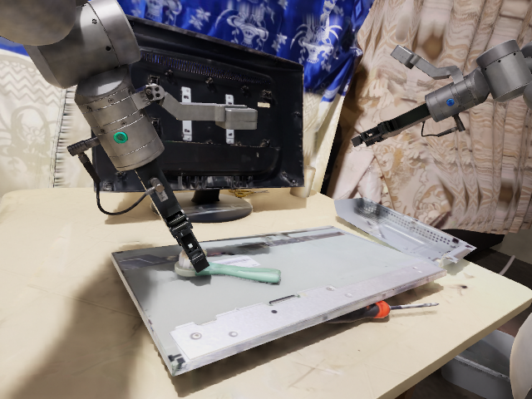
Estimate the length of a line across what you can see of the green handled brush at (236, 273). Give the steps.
Real size ≈ 13.6 cm
Edge pixels: (177, 261), (277, 282)
Size in the image = sqrt((277 - 177)^2 + (282 - 261)^2) = 102 px
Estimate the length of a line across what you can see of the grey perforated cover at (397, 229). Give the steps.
Real size ≈ 29.8 cm
Edge pixels: (333, 200), (460, 259)
Size in the image = sqrt((460 - 333)^2 + (259 - 200)^2) = 140 px
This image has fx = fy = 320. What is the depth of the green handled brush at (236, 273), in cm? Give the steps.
Distance from the camera = focal length * real size / size in the image = 320 * 13.6 / 102 = 42.7 cm
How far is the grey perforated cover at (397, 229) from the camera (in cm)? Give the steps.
Distance from the camera = focal length * real size / size in the image = 320 * 29.8 / 140 = 68.1 cm
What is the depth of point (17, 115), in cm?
60.2
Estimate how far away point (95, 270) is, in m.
0.435
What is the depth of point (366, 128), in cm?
127.5
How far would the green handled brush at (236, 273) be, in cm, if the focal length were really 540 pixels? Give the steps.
Distance from the camera = focal length * real size / size in the image = 540 * 13.6 / 102 = 72.0 cm
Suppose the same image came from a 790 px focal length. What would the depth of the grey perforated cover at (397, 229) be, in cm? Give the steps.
Distance from the camera = focal length * real size / size in the image = 790 * 29.8 / 140 = 168.2 cm
